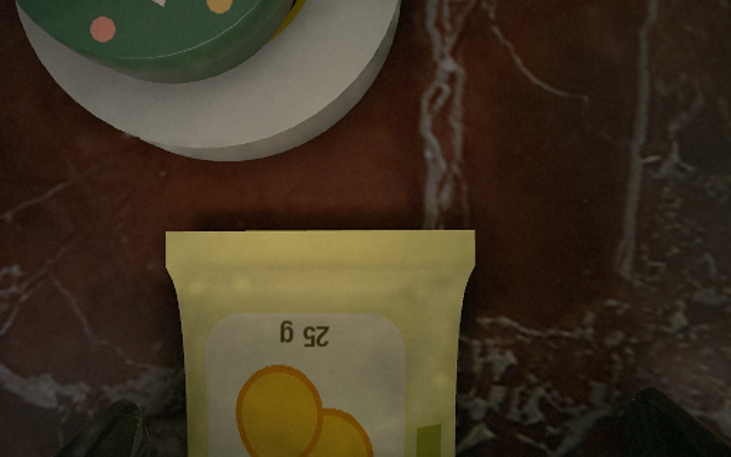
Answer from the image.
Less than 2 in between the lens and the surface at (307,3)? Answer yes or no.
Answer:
no
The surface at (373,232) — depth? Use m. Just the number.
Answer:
0.100
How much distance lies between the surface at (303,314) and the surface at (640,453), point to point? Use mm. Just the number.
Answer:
63
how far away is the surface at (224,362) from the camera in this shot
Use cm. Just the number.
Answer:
9.5
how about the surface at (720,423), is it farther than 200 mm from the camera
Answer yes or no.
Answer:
no
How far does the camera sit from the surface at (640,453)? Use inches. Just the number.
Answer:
3.6
